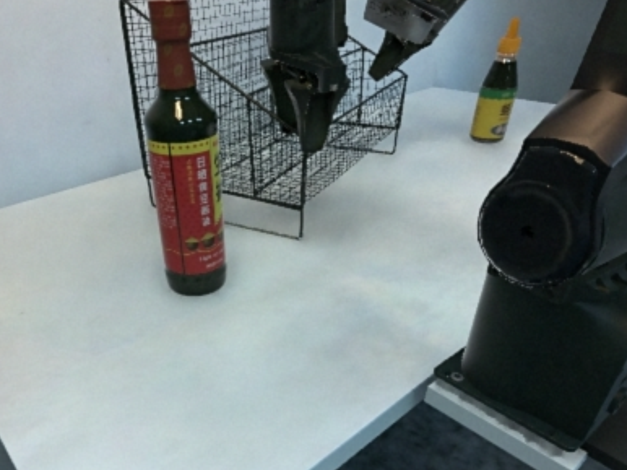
What distance separates the seasoning bottle @ (176,122) from the black wire rack @ (278,235)?
I'd say 0.227 meters.
Give me the range from the camera to the seasoning bottle @ (176,122).
The camera is 0.395 meters from the seasoning bottle @ (176,122).
Of the black wire rack @ (278,235) and the point at (385,291), is the latter farther from the camera? Yes or no?
No.
Which is closer to the camera if you compare the point at (90,226) and the point at (147,413)?
That's the point at (147,413).
I'm checking: the point at (402,465) further than 0.9 meters from the camera? Yes or no?
Yes.
Of the two, the point at (460,456) and the point at (91,241), which one is farther back?
The more distant is the point at (460,456).
At what distance from the camera does the point at (153,174) appear?
It's roughly 0.424 meters from the lens.
